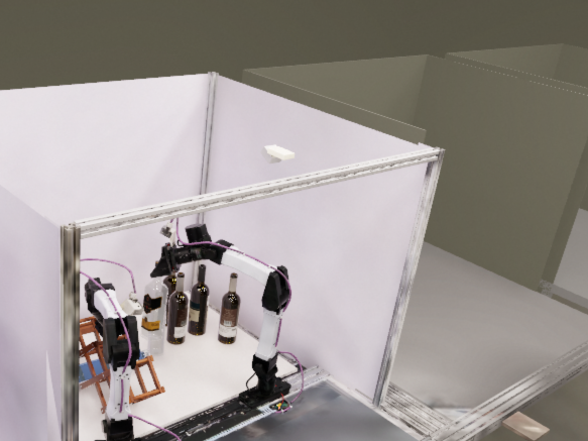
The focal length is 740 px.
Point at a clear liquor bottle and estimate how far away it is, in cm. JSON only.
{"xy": [151, 308], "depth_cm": 255.1}
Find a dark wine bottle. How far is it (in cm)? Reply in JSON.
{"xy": [179, 323], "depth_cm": 280.9}
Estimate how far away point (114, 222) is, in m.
1.519
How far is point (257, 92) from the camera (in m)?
2.731
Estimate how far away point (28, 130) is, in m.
2.486
